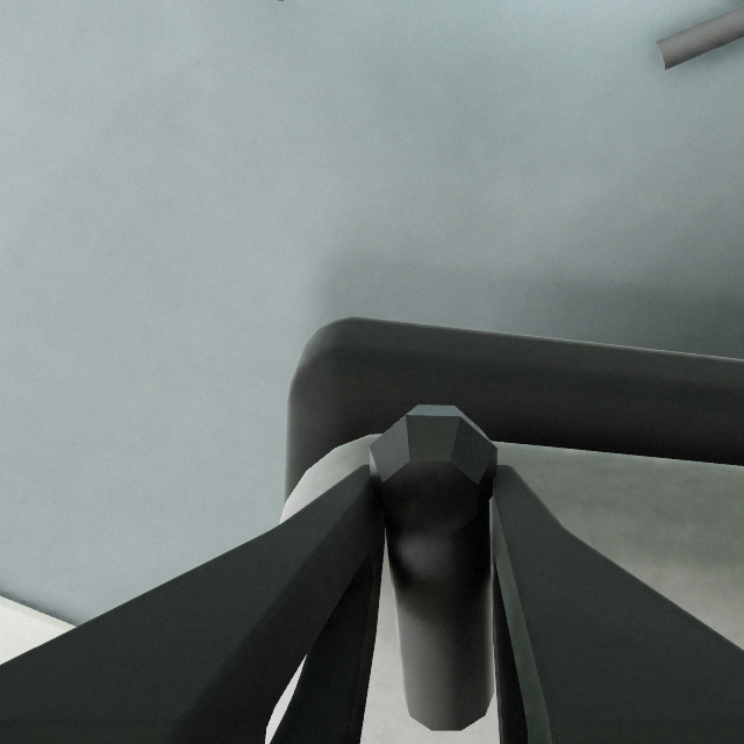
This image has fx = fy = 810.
Would lining up on the dark grey rod mean heading right?
1) No 2) Yes
2
Forward distance along the tool axis, fingertips to the dark grey rod?
1) 25.8 centimetres 2) 5.5 centimetres 3) 2.5 centimetres 4) 11.9 centimetres
1
